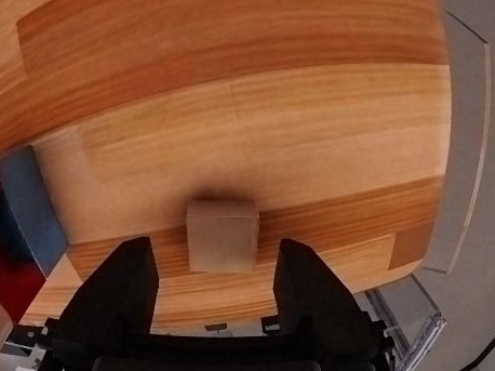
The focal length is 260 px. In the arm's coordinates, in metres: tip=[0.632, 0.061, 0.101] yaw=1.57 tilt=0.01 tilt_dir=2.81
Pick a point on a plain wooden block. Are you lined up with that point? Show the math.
Plain wooden block: at (230, 238)
Going straight down, the gripper lands at: (215, 242)
Gap right in the picture: about 0.006 m
Gap up in the picture: about 0.002 m
Picture right, in the arm's axes = (cos(yaw), sin(yaw)) = (cos(1.57), sin(1.57)) = (0.001, 1.000)
Picture up, in the arm's axes = (-sin(yaw), cos(yaw)) = (-1.000, 0.001)
Move = gap right * picture right + gap up * picture up = 0.006 * (0.001, 1.000) + 0.002 * (-1.000, 0.001) = (-0.002, 0.006) m
Target = tip + move = (0.632, 0.061) + (-0.002, 0.006) = (0.630, 0.067) m
Length of the move = sqrt((-0.002)^2 + 0.006^2) = 0.006 m
Lined up (within 0.02 m)? 0.006 < 0.02, so yes
